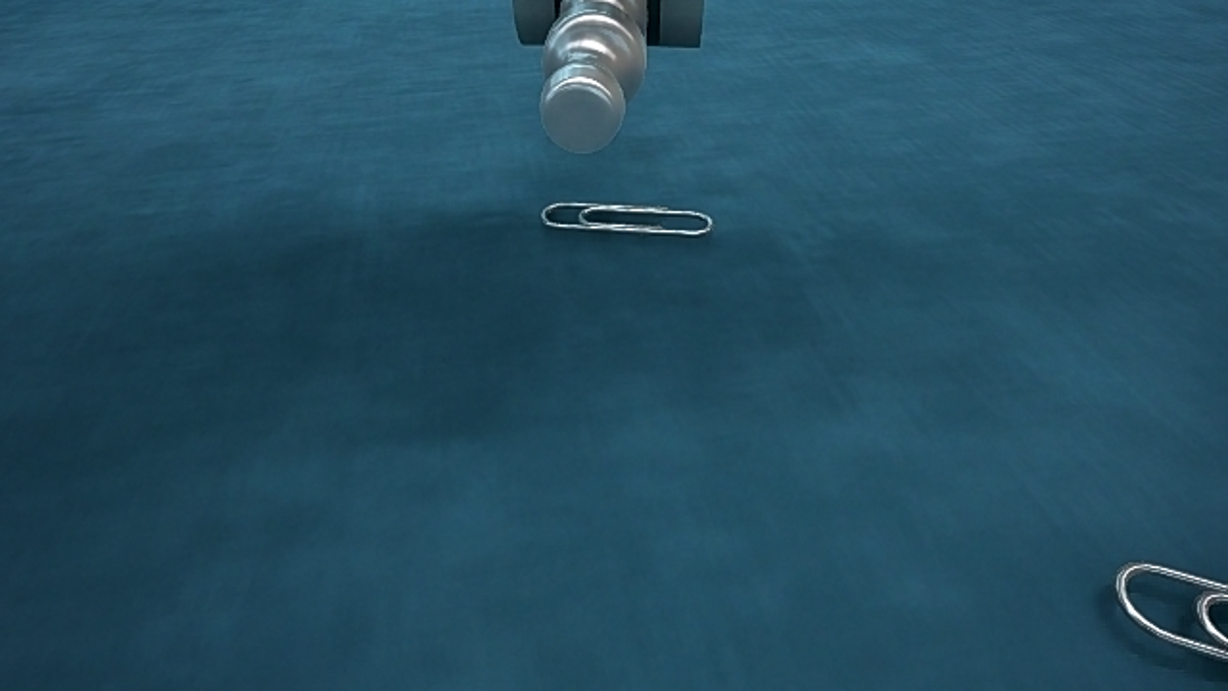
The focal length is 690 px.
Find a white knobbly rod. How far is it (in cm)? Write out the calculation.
Position in the image: (586, 54)
Edge pixels: (543, 74), (644, 78)
Apparent span = √((644 - 543)² + (78 - 74)²) = 101 px
True span ≈ 1.0 cm
Distance = focal length · true span / apparent span = 690 · 1.0 / 101 = 6.8 cm
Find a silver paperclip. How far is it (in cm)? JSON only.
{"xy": [1211, 632], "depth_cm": 5.8}
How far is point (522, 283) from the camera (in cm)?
10.1
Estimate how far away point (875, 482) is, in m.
0.074
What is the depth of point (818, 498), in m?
0.072
